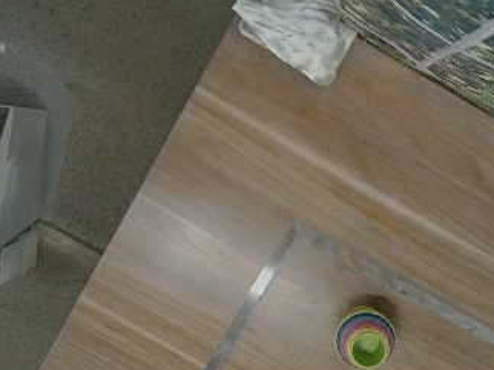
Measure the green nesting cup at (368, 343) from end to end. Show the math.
True span ~ 5.0 cm
Opposite edges: (368, 331), (368, 368)
Apparent span = 368 - 331 = 37 px
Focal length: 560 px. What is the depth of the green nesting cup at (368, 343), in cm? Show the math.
Depth = focal length * true span / apparent span = 560 * 5.0 / 37 = 75.7 cm
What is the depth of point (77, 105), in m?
1.631
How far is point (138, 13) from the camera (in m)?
1.602
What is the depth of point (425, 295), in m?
0.815
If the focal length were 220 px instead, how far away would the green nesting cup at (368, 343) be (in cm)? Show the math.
Depth = focal length * true span / apparent span = 220 * 5.0 / 37 = 29.7 cm
